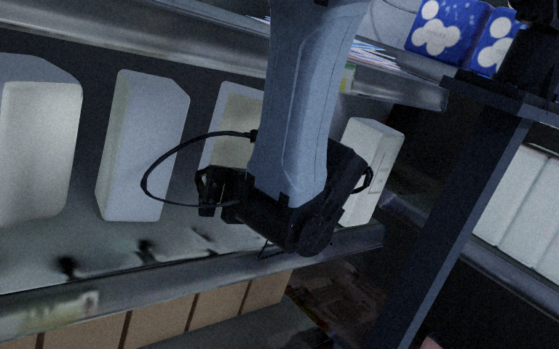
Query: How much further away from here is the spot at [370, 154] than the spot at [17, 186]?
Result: Approximately 247mm
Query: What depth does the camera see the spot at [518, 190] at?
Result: Approximately 785mm
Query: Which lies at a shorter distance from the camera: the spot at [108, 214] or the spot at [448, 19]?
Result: The spot at [108, 214]
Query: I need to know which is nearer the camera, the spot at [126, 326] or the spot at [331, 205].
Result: The spot at [331, 205]
